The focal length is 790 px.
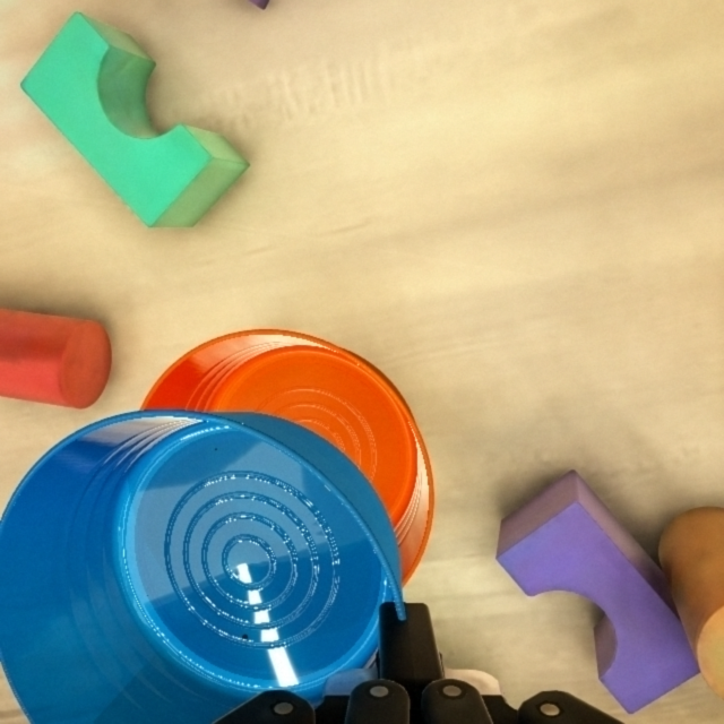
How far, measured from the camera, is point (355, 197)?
1.044ft

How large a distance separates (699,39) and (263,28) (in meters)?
0.163

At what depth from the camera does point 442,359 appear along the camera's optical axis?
0.322 m

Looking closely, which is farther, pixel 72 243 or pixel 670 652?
pixel 72 243

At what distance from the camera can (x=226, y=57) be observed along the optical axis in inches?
12.61

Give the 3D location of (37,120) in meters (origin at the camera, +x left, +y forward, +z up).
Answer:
(0.141, 0.344, 0.105)

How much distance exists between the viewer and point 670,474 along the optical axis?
309 millimetres

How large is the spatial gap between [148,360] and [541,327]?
17.0 cm

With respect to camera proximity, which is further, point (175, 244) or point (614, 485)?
point (175, 244)

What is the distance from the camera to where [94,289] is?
35.2cm

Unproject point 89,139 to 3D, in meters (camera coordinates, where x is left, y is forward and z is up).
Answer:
(0.103, 0.299, 0.084)

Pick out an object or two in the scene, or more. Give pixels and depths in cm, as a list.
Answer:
- small green block [122, 143]: 29.6 cm
- red cylinder [55, 354]: 32.0 cm
- purple notched block [646, 638]: 28.4 cm

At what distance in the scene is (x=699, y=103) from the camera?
28.4 centimetres

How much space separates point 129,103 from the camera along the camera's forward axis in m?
0.318

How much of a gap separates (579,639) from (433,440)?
103 millimetres

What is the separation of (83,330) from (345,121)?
0.138m

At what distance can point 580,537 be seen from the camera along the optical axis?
0.928 ft

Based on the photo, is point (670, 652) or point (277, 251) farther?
point (277, 251)
